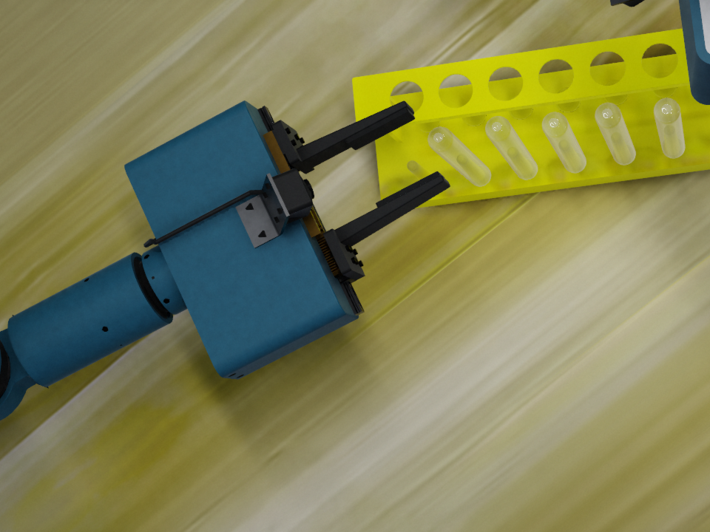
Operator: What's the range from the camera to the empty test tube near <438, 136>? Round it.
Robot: 94 cm
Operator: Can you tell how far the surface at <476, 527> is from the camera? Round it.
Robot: 108 cm
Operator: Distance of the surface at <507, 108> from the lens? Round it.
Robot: 101 cm
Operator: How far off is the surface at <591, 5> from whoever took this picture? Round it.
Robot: 110 cm
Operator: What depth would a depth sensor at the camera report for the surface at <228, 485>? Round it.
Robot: 112 cm
